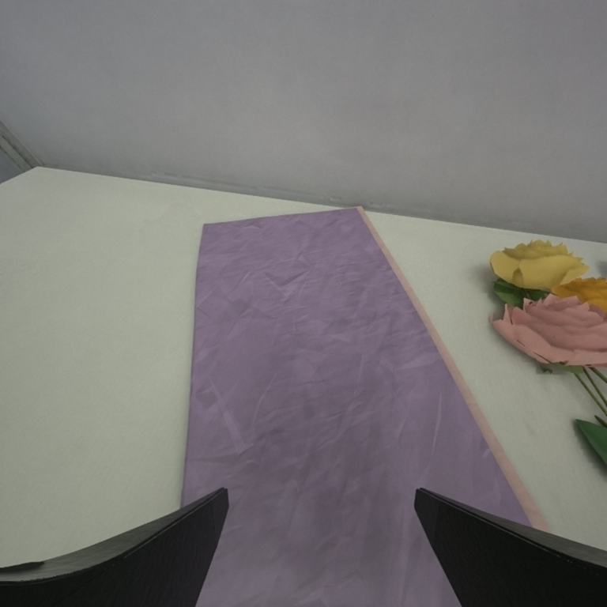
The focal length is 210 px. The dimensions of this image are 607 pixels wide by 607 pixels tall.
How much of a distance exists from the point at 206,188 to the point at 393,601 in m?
0.547

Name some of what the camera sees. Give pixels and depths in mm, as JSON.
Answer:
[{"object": "flower spray", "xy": [553, 341], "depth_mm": 184}]

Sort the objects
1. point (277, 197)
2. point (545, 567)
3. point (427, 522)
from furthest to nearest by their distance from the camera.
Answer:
point (277, 197) > point (427, 522) > point (545, 567)

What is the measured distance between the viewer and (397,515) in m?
0.141

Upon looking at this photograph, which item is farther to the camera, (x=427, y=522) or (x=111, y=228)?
(x=111, y=228)

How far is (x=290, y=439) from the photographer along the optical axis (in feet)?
0.541

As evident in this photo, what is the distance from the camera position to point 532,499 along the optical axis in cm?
14.9

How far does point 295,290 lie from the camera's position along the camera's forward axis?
25.0 cm

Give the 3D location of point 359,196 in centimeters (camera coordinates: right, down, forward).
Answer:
(9.7, -18.7, 37.0)

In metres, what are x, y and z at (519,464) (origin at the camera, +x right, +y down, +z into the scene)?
(0.165, 0.122, 0.161)

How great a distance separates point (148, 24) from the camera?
0.262 metres

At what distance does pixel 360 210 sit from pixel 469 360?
0.264 metres

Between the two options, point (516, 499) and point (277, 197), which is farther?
point (277, 197)

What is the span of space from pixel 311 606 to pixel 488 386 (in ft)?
0.670

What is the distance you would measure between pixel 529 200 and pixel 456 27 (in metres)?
0.245

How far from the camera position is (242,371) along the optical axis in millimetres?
195

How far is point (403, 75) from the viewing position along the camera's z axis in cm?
24.8

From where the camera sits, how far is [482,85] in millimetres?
241
